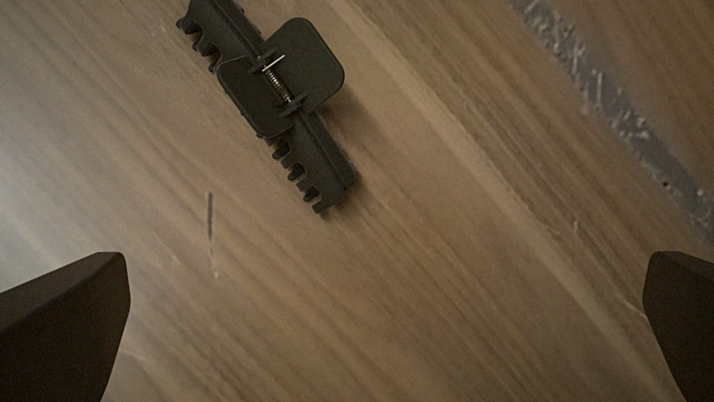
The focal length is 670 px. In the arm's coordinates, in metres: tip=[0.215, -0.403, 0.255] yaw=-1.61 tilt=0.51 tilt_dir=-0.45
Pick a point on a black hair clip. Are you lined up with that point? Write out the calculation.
Black hair clip: at (289, 85)
Where the gripper would land: (261, 266)
Offset right in the picture ≈ 0.007 m
Offset up in the picture ≈ 0.075 m
Picture right, in the arm's axes = (cos(yaw), sin(yaw)) = (cos(-1.61), sin(-1.61)) = (-0.039, -0.999)
Picture up, in the arm's axes = (-sin(yaw), cos(yaw)) = (0.999, -0.039)
Move = offset right × picture right + offset up × picture up = 0.007 × (-0.039, -0.999) + 0.075 × (0.999, -0.039) = (0.075, -0.010) m
Goal = tip + move = (0.215, -0.403) + (0.075, -0.010) = (0.290, -0.413) m
Distance to move = √(0.075² + (-0.010)²) = 0.076 m
Lined up (within 0.02 m)? 0.076 ≥ 0.02, so no
